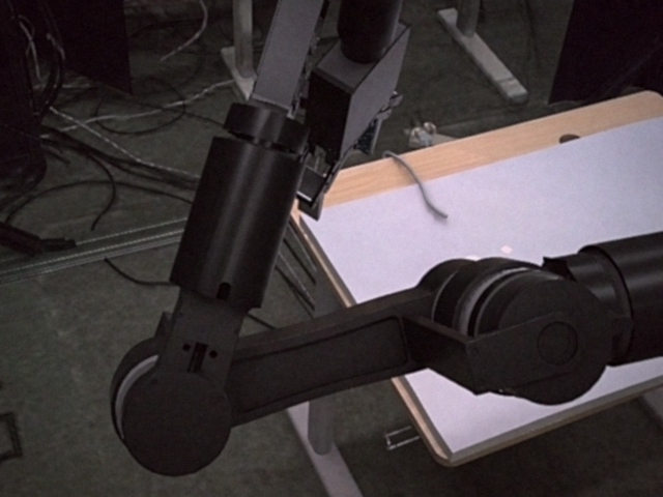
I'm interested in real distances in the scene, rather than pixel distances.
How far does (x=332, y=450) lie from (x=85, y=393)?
55.2cm

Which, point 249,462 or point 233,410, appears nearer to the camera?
point 233,410

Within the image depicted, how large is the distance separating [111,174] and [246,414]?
77.72 inches

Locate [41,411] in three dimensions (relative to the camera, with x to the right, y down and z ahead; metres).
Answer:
(-0.611, 0.344, 2.061)

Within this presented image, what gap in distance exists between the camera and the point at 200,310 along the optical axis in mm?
654

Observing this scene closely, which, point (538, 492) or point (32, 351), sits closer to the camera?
point (538, 492)

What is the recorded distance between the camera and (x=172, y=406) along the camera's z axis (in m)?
0.66

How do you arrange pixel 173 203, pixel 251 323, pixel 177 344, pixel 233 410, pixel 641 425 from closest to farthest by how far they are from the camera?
pixel 177 344 < pixel 233 410 < pixel 641 425 < pixel 251 323 < pixel 173 203

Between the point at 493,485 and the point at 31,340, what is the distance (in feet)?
3.48

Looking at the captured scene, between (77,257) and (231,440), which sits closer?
(231,440)

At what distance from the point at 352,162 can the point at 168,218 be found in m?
0.55

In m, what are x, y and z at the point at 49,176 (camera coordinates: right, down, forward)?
(-0.750, -0.191, 2.596)

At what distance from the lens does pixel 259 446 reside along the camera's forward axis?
6.633ft

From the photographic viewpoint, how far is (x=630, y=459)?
80.25 inches

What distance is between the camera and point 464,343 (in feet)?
2.03

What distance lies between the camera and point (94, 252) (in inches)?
93.50

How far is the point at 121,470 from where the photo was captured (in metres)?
1.97

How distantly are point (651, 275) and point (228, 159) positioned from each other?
1.016ft

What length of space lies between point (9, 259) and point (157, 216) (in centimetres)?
37.2

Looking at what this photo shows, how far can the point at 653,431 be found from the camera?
6.861ft

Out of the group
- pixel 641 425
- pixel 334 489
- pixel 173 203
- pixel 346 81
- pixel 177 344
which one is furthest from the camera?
pixel 173 203

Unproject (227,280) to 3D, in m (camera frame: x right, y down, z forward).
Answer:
(-0.068, 0.021, 0.638)

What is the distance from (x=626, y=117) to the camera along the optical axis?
185.2cm
